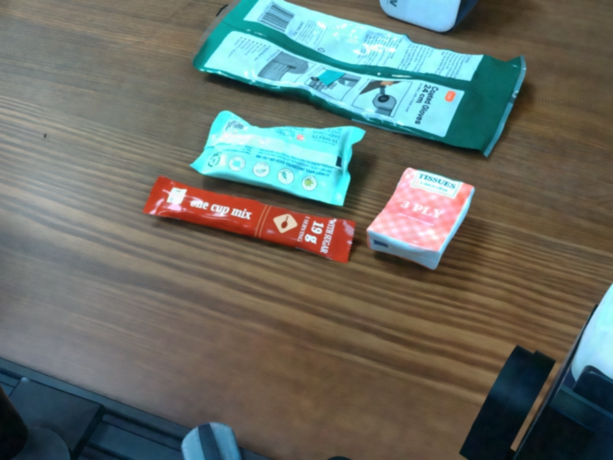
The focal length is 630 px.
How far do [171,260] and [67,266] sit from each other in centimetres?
7.2

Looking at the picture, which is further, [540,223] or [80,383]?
[540,223]

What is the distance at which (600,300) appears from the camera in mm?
421

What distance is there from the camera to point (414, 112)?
0.539m

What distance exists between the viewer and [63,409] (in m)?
0.336

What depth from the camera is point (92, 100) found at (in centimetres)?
57.6

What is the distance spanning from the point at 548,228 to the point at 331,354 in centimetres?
19.6

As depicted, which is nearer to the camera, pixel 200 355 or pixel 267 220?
pixel 200 355

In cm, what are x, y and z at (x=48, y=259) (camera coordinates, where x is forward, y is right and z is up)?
(44.6, -18.3, -2.1)

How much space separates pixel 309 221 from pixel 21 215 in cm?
21.9

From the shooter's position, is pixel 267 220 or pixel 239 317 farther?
pixel 267 220

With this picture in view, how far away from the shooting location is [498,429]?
20.0 centimetres

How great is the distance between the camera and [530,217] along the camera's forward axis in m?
0.475

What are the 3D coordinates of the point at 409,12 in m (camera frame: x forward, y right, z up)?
(0.660, 0.108, 0.228)

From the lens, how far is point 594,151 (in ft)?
1.731

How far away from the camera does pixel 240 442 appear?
0.354 m

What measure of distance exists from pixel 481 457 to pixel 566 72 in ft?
1.648
